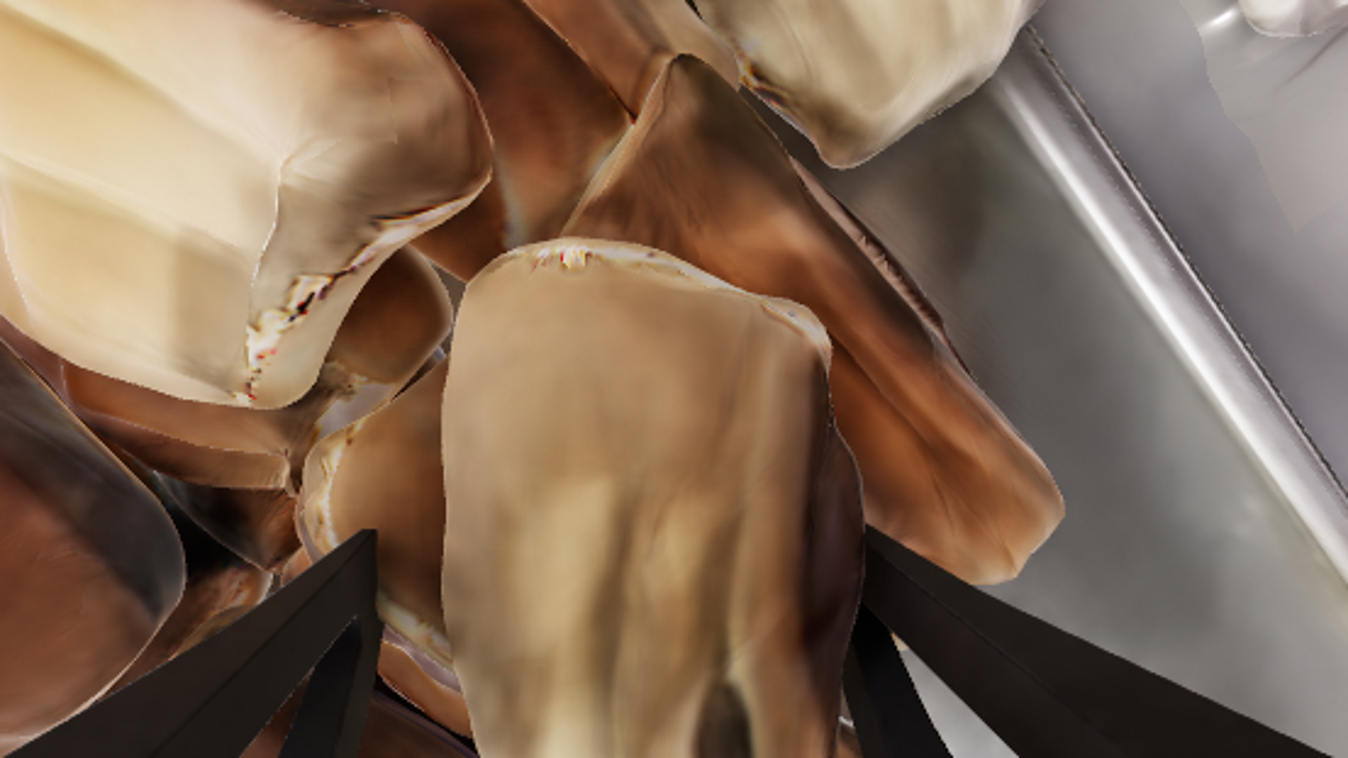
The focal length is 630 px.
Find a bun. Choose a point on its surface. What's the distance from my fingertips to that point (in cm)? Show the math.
Where the fingertips would meet: pixel (601, 547), depth ≈ 11.3 cm
Bun: pixel (588, 469), depth ≈ 8.8 cm
Forward = object depth - fingertip depth = 8.8 - 11.3 = -2.5 cm
Right of the fingertips ≈ -0.1 cm
Down from the fingertips ≈ -1.7 cm
Distance = √(forward² + right² + down²) = √((-2.5)² + (-0.1)² + (-1.7)²) = 3.0 cm
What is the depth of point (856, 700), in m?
0.10
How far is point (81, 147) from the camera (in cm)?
7.7
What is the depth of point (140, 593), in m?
0.12
